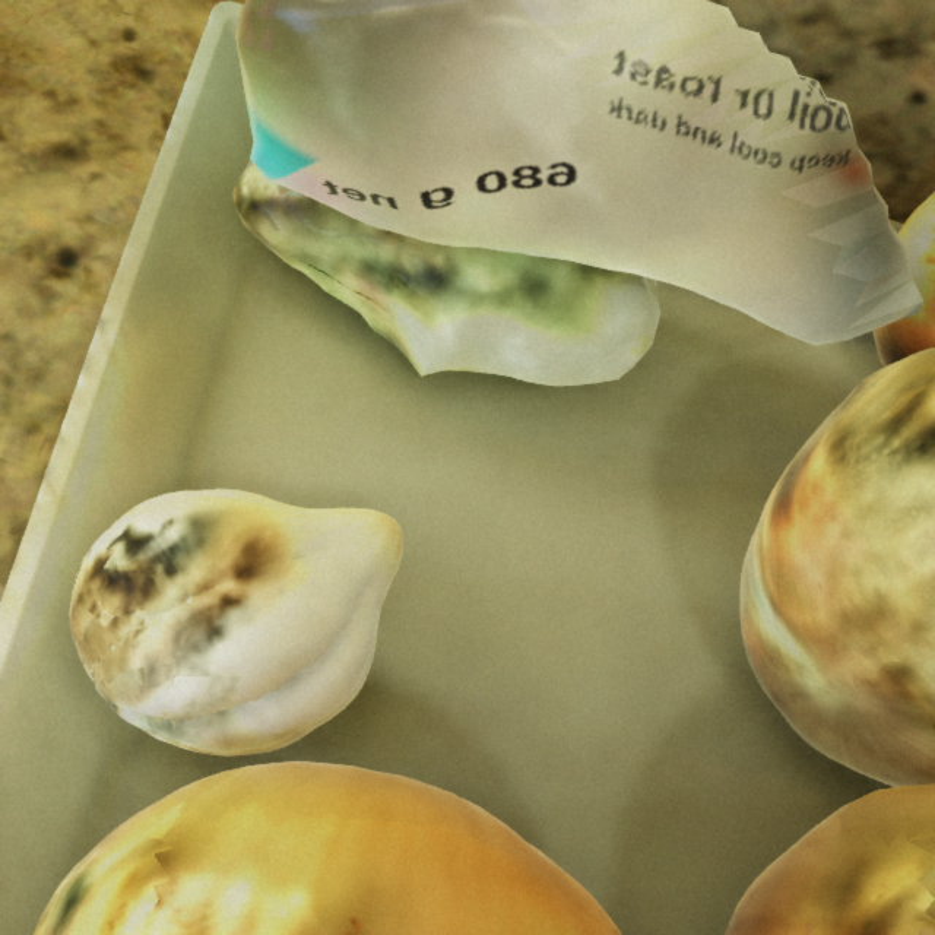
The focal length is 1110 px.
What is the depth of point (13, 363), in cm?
24.7
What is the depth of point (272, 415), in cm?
25.4
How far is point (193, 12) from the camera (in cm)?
31.4
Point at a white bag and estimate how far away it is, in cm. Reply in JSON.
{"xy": [596, 164], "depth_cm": 19.9}
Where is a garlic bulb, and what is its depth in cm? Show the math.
Pixel: (281, 604)
Opposite edges: (71, 599), (375, 644)
Size in the image = √((375 − 71)² + (644 − 599)²) = 307 px
Physical size ≈ 4.8 cm
Depth = focal length × physical size ÷ size in the image = 1110 × 4.8 ÷ 307 = 17.4 cm
